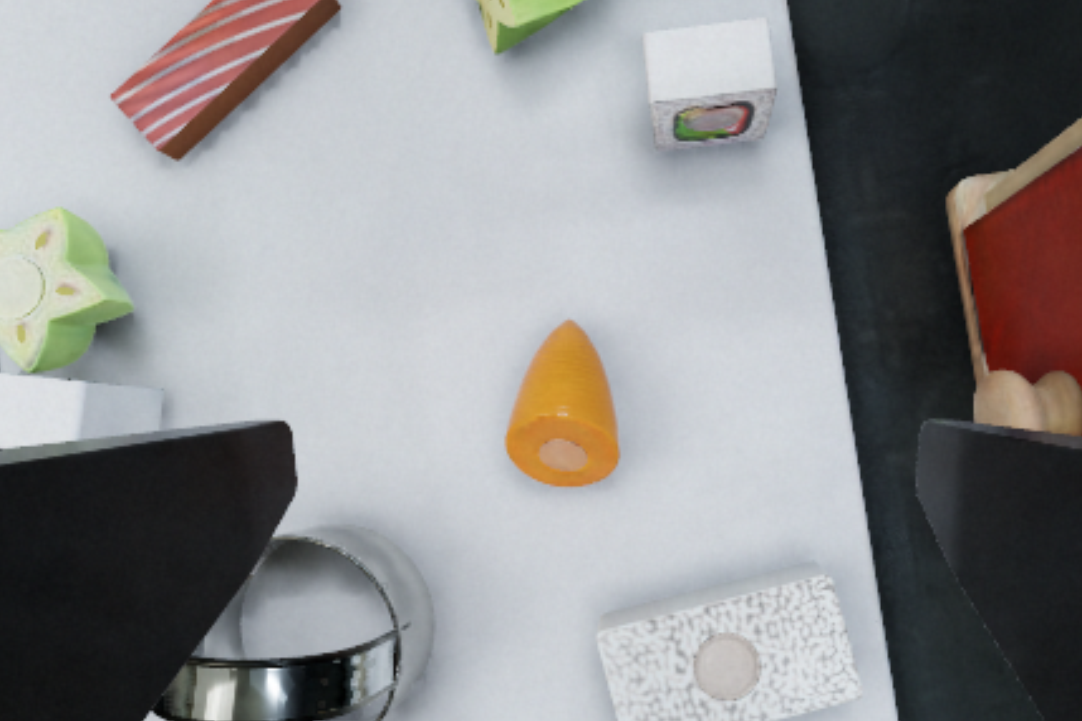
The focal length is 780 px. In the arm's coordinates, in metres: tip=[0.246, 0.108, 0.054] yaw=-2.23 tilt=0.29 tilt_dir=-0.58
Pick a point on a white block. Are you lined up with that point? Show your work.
White block: pixel (773, 623)
Going straight down, the gripper lands at: (637, 447)
Offset right in the image ≈ 0.039 m
Offset up in the image ≈ -0.051 m
Image right, in the arm's axes = (cos(yaw), sin(yaw)) = (cos(-2.23), sin(-2.23)) = (-0.612, -0.790)
Image up, in the arm's axes = (-sin(yaw), cos(yaw)) = (0.790, -0.612)
Move = offset right · image right + offset up · image up = 0.039 · (-0.612, -0.790) + (-0.051) · (0.790, -0.612) = (-0.064, 0.000) m
Goal = tip + move = (0.246, 0.108) + (-0.064, 0.000) = (0.182, 0.108) m
Length of the move = √((-0.064)² + 0.000²) = 0.064 m
Lined up (within 0.02 m)? 0.064 ≥ 0.02, so no
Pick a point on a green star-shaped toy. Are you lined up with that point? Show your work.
Green star-shaped toy: pixel (16, 301)
Going straight down, the gripper lands at: (637, 447)
Offset right in the image ≈ -0.179 m
Offset up in the image ≈ 0.043 m
Image right, in the arm's axes = (cos(yaw), sin(yaw)) = (cos(-2.23), sin(-2.23)) = (-0.612, -0.790)
Image up, in the arm's axes = (-sin(yaw), cos(yaw)) = (0.790, -0.612)
Move = offset right · image right + offset up · image up = -0.179 · (-0.612, -0.790) + 0.043 · (0.790, -0.612) = (0.144, 0.115) m
Goal = tip + move = (0.246, 0.108) + (0.144, 0.115) = (0.390, 0.223) m
Length of the move = √(0.144² + 0.115²) = 0.184 m
Lined up (within 0.02 m)? 0.184 ≥ 0.02, so no
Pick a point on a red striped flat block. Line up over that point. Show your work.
Red striped flat block: pixel (261, 44)
Going straight down, the gripper lands at: (637, 447)
Offset right in the image ≈ -0.120 m
Offset up in the image ≈ 0.130 m
Image right, in the arm's axes = (cos(yaw), sin(yaw)) = (cos(-2.23), sin(-2.23)) = (-0.612, -0.790)
Image up, in the arm's axes = (-sin(yaw), cos(yaw)) = (0.790, -0.612)
Move = offset right · image right + offset up · image up = -0.120 · (-0.612, -0.790) + 0.130 · (0.790, -0.612) = (0.176, 0.015) m
Goal = tip + move = (0.246, 0.108) + (0.176, 0.015) = (0.422, 0.123) m
Length of the move = √(0.176² + 0.015²) = 0.177 m
Lined up already (within 0.02 m)? 0.177 ≥ 0.02, so no
